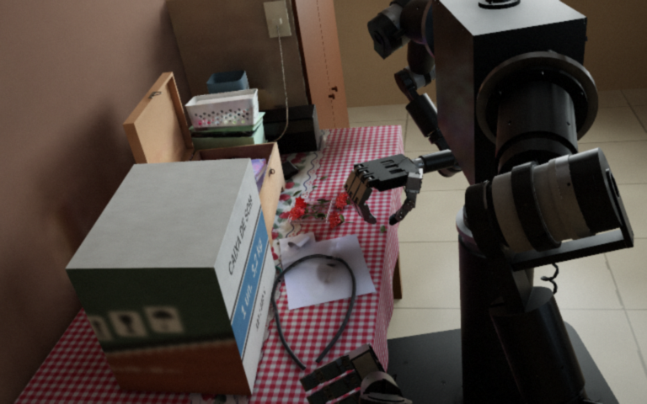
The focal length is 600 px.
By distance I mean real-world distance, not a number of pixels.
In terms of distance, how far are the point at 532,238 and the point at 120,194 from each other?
944 millimetres

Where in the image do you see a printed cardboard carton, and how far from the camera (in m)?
(204, 226), 1.165 m

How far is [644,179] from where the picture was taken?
9.799ft

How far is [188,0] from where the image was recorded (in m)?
2.06

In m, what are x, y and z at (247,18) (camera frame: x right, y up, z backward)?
(-0.261, 0.629, -2.060)

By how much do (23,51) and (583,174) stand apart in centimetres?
125.1

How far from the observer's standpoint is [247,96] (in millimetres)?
1917

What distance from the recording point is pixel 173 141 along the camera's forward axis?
69.86 inches

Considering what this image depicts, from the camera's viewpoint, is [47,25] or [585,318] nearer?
[47,25]

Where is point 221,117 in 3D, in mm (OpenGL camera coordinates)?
(-312, 260, -1851)

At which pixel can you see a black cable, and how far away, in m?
(352, 304), 1.395 m

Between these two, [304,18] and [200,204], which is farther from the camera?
[304,18]

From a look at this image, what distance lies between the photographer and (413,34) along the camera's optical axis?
133.8cm

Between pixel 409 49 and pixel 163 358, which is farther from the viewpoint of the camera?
pixel 409 49

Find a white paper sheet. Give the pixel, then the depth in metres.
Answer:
(308,291), 1.465 metres

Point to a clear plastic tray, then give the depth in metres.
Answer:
(310, 219), 1.736 metres

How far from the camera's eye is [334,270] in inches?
59.85

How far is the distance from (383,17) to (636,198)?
2035 millimetres

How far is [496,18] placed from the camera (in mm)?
948

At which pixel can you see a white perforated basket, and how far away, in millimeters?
(244, 103), 1824 millimeters

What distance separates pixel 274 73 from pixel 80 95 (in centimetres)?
75.6

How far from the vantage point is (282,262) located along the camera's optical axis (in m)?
1.58
